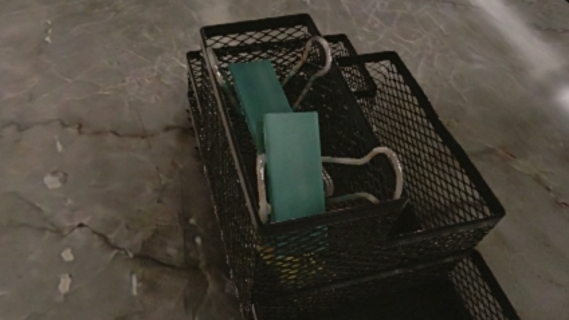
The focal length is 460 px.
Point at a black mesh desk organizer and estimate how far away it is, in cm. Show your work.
Pixel: (407, 281)
Opposite edges: (222, 246), (481, 175)
Span in the image = sqrt((481 - 222)^2 + (246 - 175)^2) = 269 px
Physical span: about 11.4 cm
Depth = focal length * physical span / span in the image = 460 * 11.4 / 269 = 19.5 cm
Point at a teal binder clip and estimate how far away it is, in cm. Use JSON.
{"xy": [259, 76], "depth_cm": 21.0}
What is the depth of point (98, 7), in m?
0.359
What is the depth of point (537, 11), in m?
0.384
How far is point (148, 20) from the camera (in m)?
0.352
